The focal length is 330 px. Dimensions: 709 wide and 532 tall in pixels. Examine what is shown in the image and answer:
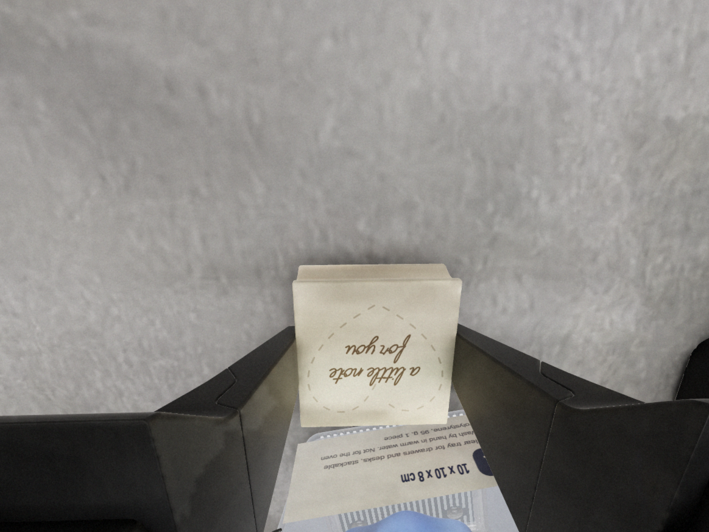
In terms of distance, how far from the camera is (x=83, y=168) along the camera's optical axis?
121 millimetres

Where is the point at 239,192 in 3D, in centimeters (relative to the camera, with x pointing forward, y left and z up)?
(12.4, 4.4, 2.8)

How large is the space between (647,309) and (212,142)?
0.19 m

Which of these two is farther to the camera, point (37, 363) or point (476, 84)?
point (37, 363)

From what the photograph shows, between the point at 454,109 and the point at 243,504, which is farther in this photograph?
the point at 454,109

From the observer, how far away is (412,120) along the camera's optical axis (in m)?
0.12

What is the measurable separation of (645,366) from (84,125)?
0.832ft

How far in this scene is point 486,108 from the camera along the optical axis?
0.392 ft

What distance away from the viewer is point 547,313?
0.14 m

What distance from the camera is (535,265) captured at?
13.6 centimetres

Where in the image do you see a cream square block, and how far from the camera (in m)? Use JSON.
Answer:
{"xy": [363, 373], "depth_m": 0.101}

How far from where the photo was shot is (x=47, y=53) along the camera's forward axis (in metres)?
0.11

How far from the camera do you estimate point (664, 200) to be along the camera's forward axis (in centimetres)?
13.2

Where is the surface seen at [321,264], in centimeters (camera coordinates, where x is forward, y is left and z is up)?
(13.3, 1.3, 0.1)

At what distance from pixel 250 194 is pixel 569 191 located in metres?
0.12

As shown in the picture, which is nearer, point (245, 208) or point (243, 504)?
point (243, 504)

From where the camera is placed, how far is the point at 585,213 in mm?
131

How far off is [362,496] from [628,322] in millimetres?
133
